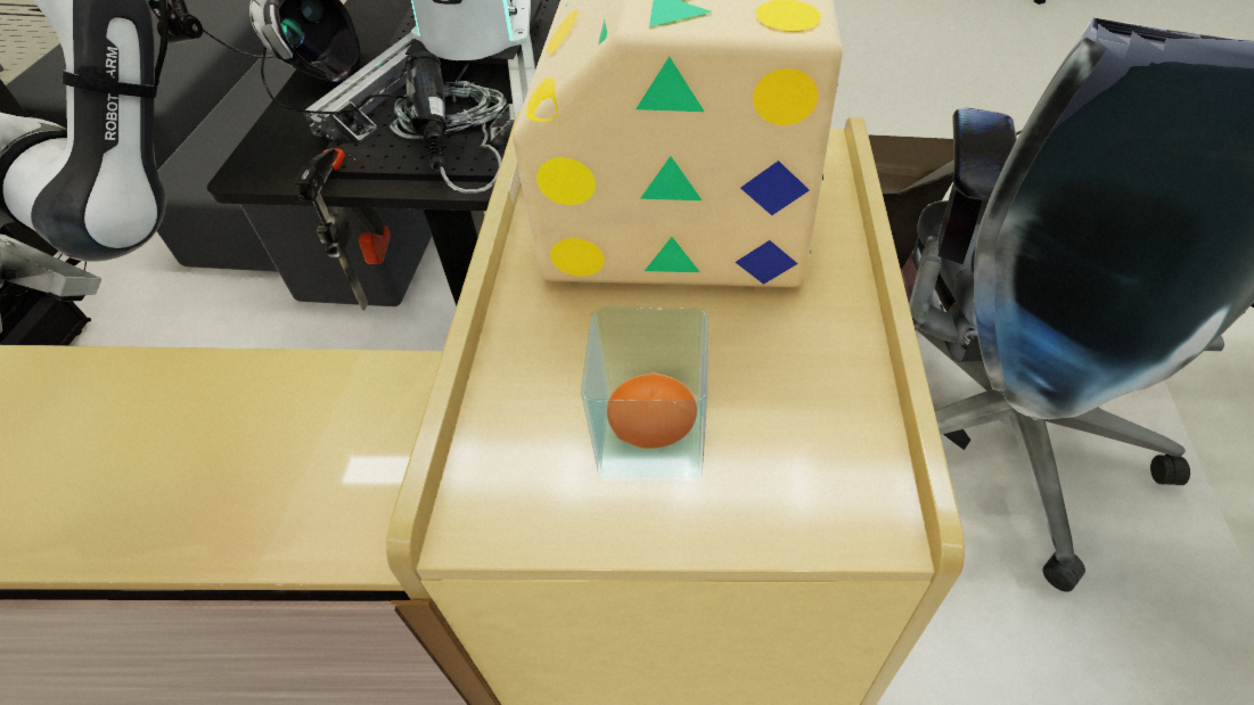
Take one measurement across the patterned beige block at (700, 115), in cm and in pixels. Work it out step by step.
Physical size ≈ 17.0 cm
Edge pixels: (520, 111), (831, 119)
Size in pixels = √((831 - 520)² + (119 - 111)²) = 311 px
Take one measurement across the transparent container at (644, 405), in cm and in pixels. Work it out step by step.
Physical size ≈ 9.4 cm
Edge pixels: (644, 306), (644, 480)
Size in pixels = 480 - 306 = 174 px
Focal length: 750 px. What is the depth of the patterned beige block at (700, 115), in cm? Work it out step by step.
Depth = focal length · physical size / size in pixels = 750 · 17.0 / 311 = 41.0 cm
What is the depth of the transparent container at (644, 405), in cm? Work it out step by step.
Depth = focal length · physical size / size in pixels = 750 · 9.4 / 174 = 40.5 cm
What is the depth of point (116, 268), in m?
1.88
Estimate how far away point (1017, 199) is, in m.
0.93
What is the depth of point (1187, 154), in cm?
81.2
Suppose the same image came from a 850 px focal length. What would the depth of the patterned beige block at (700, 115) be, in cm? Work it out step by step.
Depth = focal length · physical size / size in pixels = 850 · 17.0 / 311 = 46.5 cm
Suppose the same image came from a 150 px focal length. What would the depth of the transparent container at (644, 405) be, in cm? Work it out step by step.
Depth = focal length · physical size / size in pixels = 150 · 9.4 / 174 = 8.1 cm
